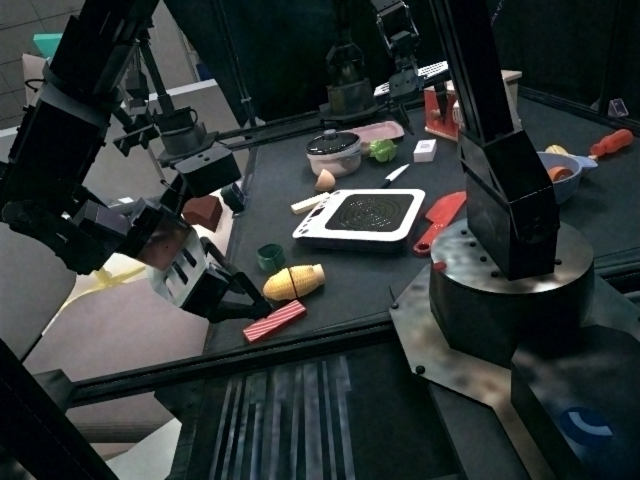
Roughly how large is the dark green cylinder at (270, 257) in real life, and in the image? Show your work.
Real span ≈ 3.8 cm
Edge pixels: (259, 261), (283, 253)
Span in the image = √((283 − 259)² + (261 − 253)²) = 25 px
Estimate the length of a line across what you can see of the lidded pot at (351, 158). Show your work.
Real span ≈ 10.2 cm
Edge pixels: (312, 167), (359, 157)
Span in the image = √((359 − 312)² + (167 − 157)²) = 48 px
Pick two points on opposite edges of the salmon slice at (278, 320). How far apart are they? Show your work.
Real span ≈ 7.6 cm
Edge pixels: (247, 339), (303, 306)
Span in the image = √((303 − 247)² + (339 − 306)²) = 65 px
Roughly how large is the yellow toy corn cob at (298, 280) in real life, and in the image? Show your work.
Real span ≈ 7.9 cm
Edge pixels: (264, 292), (323, 272)
Span in the image = √((323 − 264)² + (292 − 272)²) = 62 px
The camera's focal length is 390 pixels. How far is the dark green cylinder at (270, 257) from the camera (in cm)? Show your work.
Depth = focal length × real span / span in the image = 390 × 3.8 / 25 = 59.3 cm
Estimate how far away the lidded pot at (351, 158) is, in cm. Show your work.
Depth = focal length × real span / span in the image = 390 × 10.2 / 48 = 82.9 cm
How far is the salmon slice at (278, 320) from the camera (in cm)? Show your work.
Depth = focal length × real span / span in the image = 390 × 7.6 / 65 = 45.6 cm
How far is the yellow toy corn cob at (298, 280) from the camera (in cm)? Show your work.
Depth = focal length × real span / span in the image = 390 × 7.9 / 62 = 49.7 cm
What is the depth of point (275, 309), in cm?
49.9
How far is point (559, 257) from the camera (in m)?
0.308
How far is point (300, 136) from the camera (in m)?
1.158
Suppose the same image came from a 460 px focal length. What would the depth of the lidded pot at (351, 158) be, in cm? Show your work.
Depth = focal length × real span / span in the image = 460 × 10.2 / 48 = 97.8 cm
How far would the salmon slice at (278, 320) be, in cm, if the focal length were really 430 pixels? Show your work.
Depth = focal length × real span / span in the image = 430 × 7.6 / 65 = 50.3 cm
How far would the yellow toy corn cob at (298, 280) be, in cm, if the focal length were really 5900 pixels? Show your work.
Depth = focal length × real span / span in the image = 5900 × 7.9 / 62 = 751.8 cm
